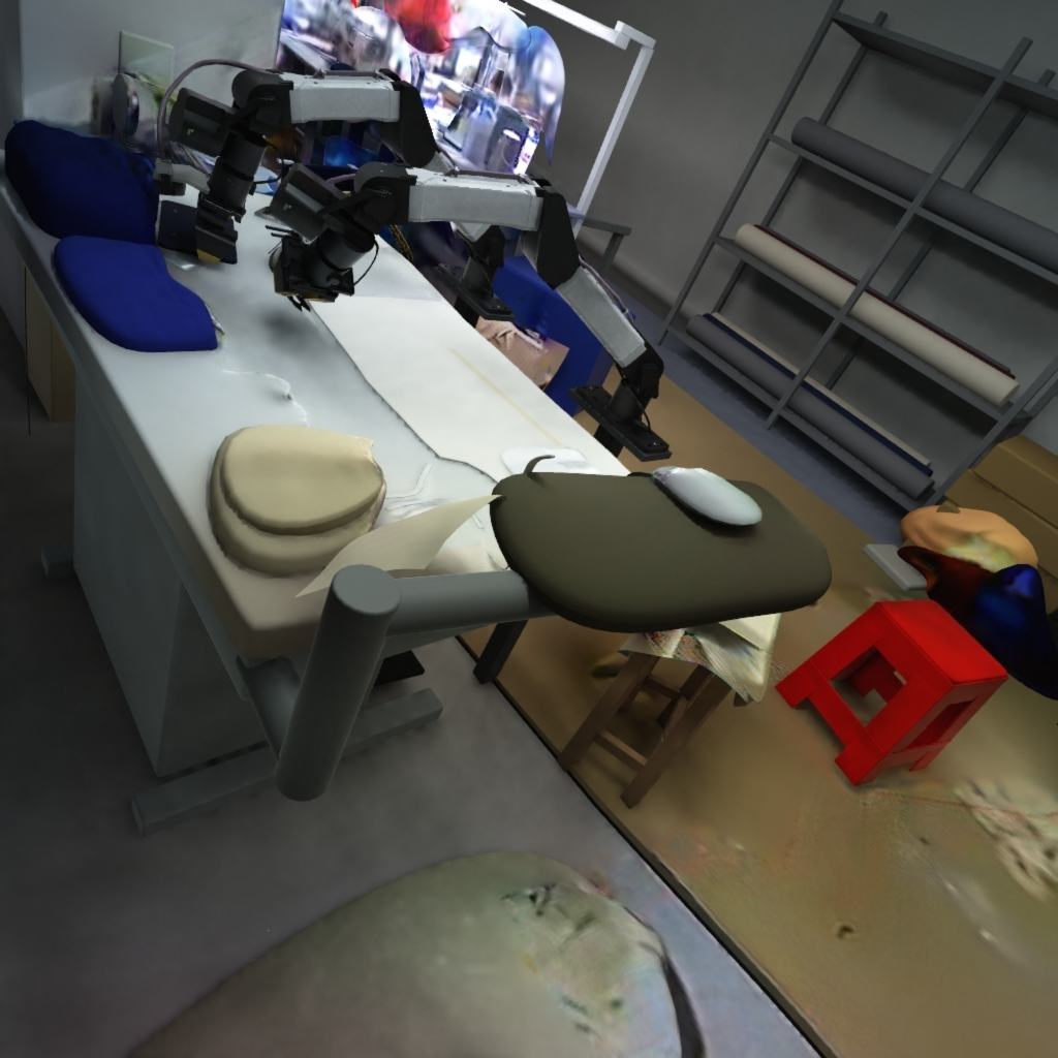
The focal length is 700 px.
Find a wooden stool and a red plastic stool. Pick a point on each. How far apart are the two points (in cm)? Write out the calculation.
Wooden stool: pixel (638, 788), depth ≈ 147.3 cm
Red plastic stool: pixel (954, 675), depth ≈ 164.4 cm
Offset in the image plane ≈ 79.8 cm
Depth offset = 164.4 - 147.3 = 17.1 cm
Total distance = sqrt(offset in the image plane^2 + depth offset^2) = sqrt(79.8^2 + 17.1^2) = 81.6 cm
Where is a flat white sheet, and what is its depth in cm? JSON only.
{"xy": [484, 394], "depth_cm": 113.3}
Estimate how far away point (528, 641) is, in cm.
179.4
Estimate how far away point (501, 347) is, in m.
2.806
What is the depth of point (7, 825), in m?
1.069
